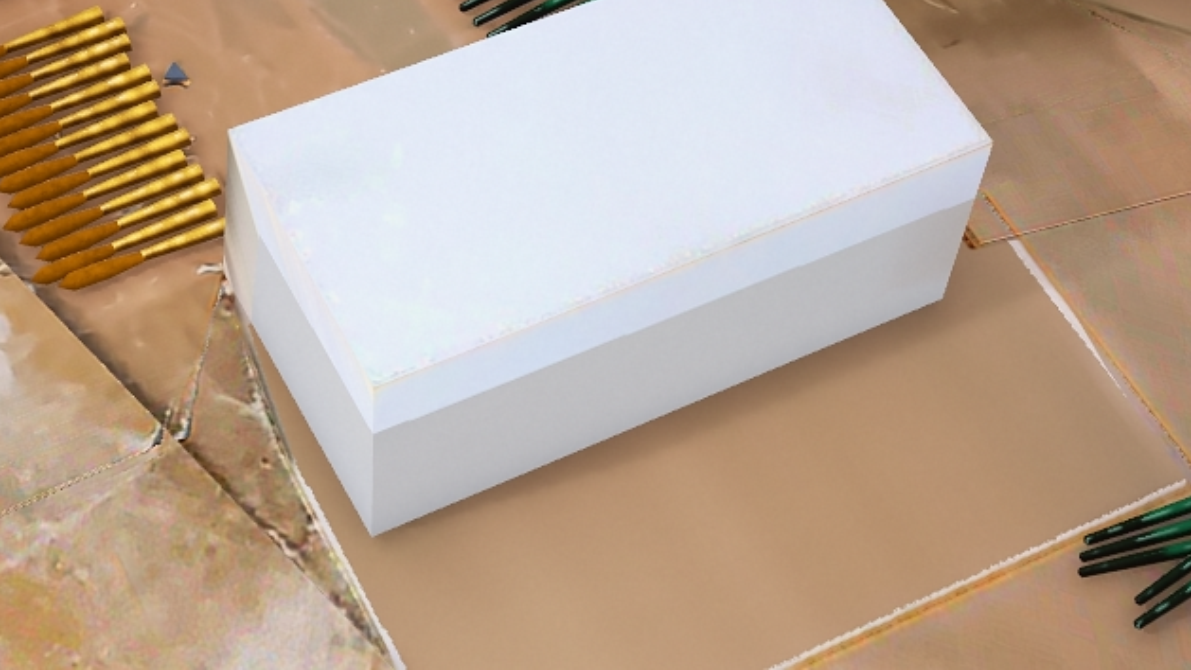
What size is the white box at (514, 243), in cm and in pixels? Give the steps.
Actual size ≈ 23.2 cm
Opposite edges: (265, 348), (935, 68)
Size in the image = √((935 - 265)² + (348 - 68)²) = 726 px
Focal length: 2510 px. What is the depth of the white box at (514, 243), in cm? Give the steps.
Depth = focal length · actual size / size in the image = 2510 · 23.2 / 726 = 80.2 cm
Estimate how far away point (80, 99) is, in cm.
87.6
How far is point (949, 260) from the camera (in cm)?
83.7
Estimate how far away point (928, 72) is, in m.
0.806
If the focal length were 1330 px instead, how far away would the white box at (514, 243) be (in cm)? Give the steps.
Depth = focal length · actual size / size in the image = 1330 · 23.2 / 726 = 42.5 cm
